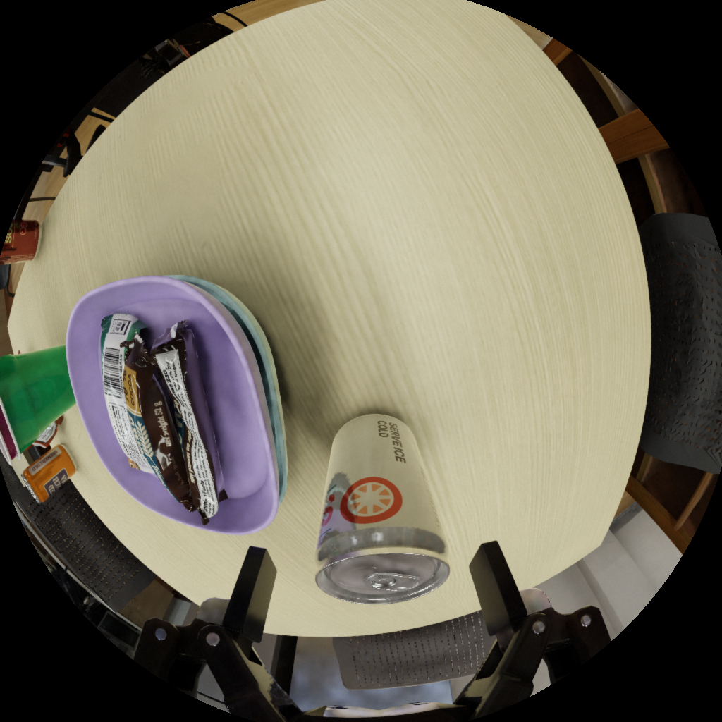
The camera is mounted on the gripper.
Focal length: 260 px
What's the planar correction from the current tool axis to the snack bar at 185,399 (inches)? Move the gripper 4in left and 2in up.
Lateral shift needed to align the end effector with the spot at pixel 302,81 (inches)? About 2in left.
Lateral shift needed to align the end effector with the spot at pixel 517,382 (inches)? About 4in right.
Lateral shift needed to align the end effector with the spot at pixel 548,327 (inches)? About 5in right.
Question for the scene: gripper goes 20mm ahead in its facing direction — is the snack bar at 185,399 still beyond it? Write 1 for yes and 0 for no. 1
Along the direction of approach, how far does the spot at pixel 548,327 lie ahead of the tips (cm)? Roughly 9cm ahead of the tips.
